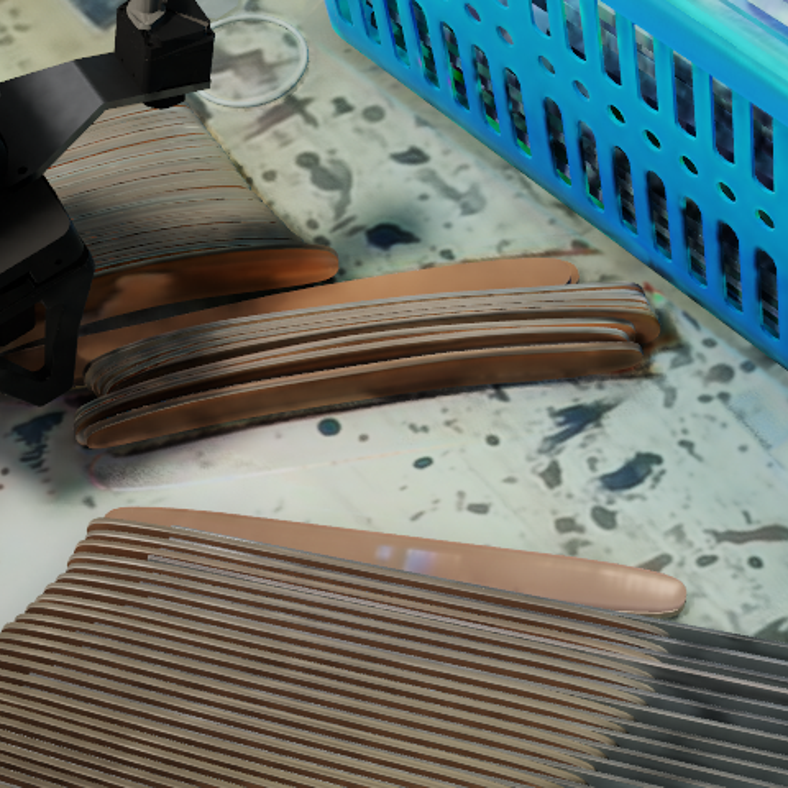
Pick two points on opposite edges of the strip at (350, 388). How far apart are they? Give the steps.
Real span ≈ 19.4 cm
Edges: (88, 428), (639, 345)
Apparent span = √((639 - 88)² + (428 - 345)²) = 557 px
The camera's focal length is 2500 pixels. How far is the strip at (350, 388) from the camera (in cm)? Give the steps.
Depth = focal length · real span / apparent span = 2500 · 19.4 / 557 = 87.1 cm
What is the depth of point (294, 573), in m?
0.813
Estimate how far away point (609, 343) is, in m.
0.879
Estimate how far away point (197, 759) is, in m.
0.768
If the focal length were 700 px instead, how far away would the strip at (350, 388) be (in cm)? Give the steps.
Depth = focal length · real span / apparent span = 700 · 19.4 / 557 = 24.4 cm
